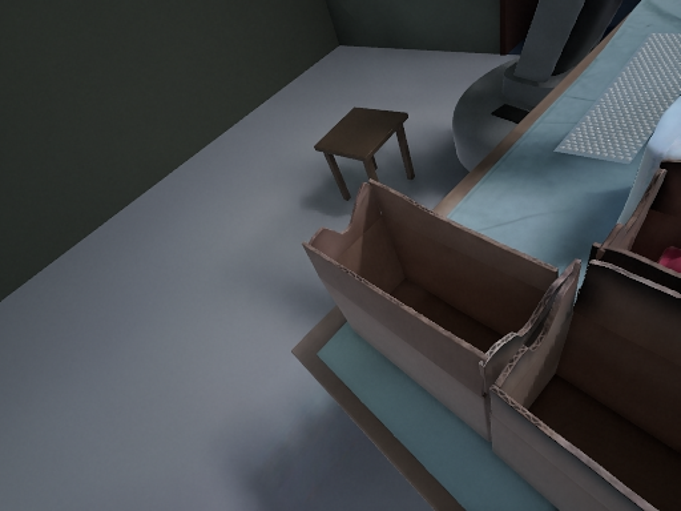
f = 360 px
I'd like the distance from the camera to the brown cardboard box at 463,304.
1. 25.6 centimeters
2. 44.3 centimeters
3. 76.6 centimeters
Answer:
2
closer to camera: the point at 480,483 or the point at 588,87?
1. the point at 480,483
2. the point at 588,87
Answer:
1
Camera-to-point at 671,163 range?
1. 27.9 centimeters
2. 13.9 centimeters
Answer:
1
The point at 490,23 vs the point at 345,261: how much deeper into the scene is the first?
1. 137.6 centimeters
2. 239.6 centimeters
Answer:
1
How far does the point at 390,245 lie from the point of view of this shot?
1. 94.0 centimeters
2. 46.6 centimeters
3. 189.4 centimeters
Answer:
2
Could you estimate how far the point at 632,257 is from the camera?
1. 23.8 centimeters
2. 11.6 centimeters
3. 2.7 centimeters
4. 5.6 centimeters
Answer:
1
